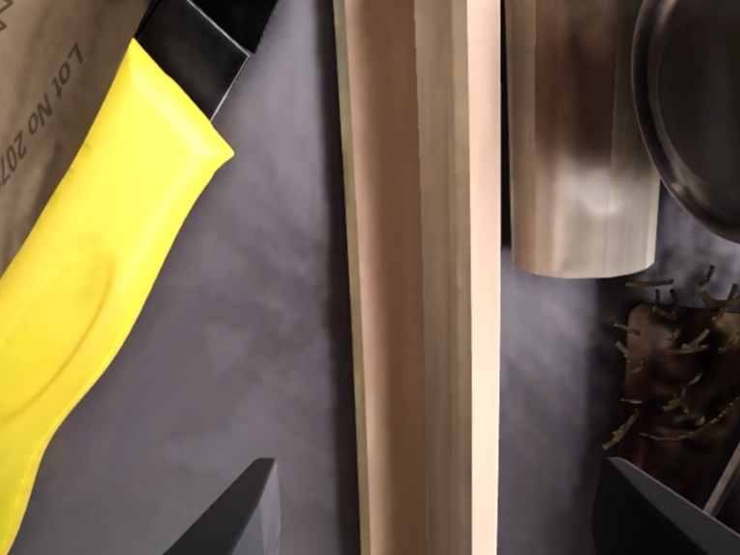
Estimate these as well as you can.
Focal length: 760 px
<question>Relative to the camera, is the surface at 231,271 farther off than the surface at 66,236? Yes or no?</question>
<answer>Yes</answer>
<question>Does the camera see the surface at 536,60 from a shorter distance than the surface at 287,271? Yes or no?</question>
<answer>Yes</answer>
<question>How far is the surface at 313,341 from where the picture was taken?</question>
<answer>About 0.178 m</answer>
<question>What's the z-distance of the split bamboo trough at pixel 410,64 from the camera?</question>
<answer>About 0.157 m</answer>
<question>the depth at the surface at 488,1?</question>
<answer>About 0.130 m</answer>
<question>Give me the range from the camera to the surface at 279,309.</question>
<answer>About 0.173 m</answer>
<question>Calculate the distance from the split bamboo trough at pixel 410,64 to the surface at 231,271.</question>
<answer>About 0.059 m</answer>
